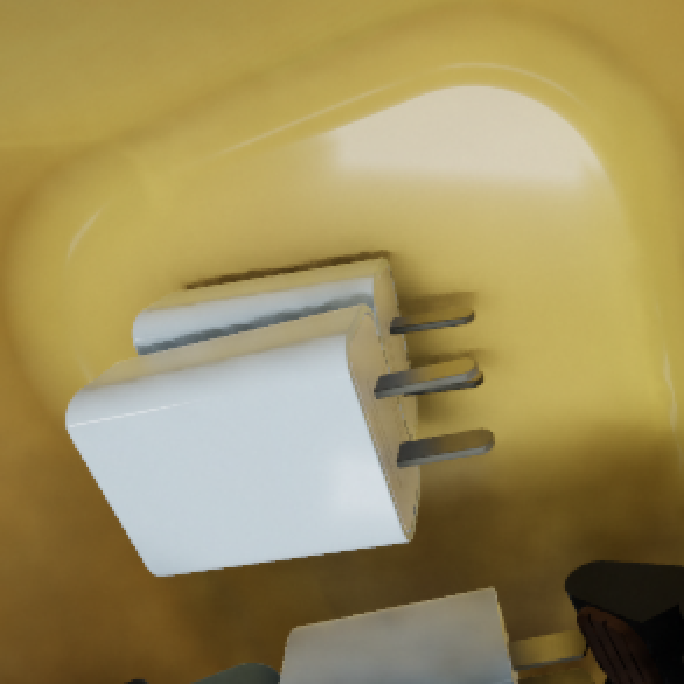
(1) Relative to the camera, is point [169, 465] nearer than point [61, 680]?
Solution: yes
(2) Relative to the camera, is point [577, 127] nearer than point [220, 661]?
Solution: yes
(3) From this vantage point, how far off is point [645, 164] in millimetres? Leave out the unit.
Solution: 101
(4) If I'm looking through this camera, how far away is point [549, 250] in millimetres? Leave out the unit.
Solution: 112
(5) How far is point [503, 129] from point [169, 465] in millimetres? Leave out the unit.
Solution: 80
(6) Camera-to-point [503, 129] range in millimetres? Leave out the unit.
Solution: 106
